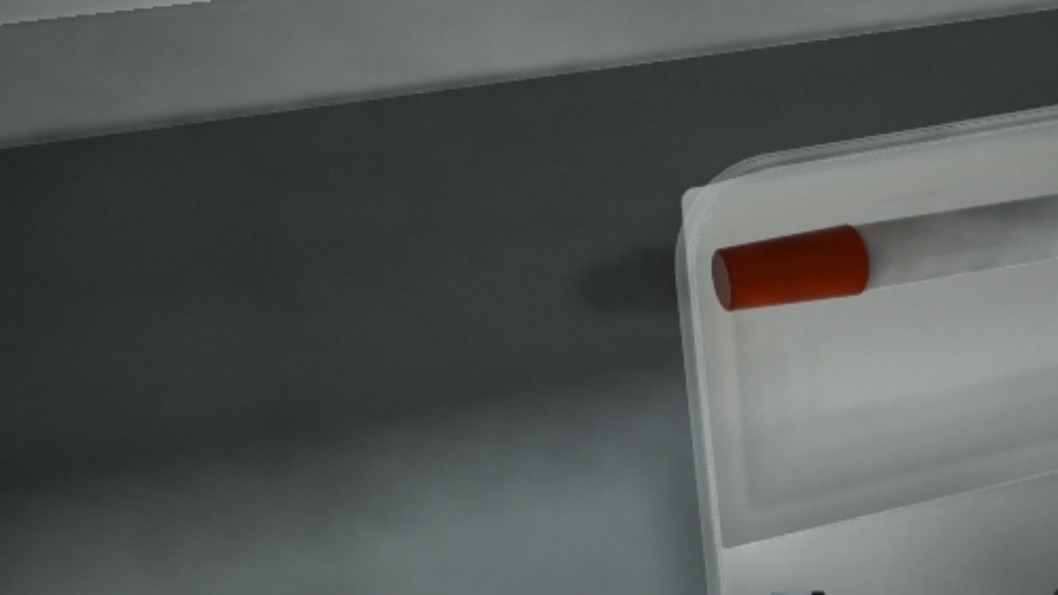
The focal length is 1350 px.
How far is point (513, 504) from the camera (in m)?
0.301
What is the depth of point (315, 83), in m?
0.145
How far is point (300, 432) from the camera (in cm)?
28.2
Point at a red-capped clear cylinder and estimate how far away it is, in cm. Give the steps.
Position in the image: (971, 239)
Opposite edges: (982, 204), (993, 269)
Size in pixels = √((993 − 982)² + (269 − 204)²) = 66 px
Physical size ≈ 1.5 cm
Depth = focal length × physical size ÷ size in pixels = 1350 × 1.5 ÷ 66 = 30.7 cm
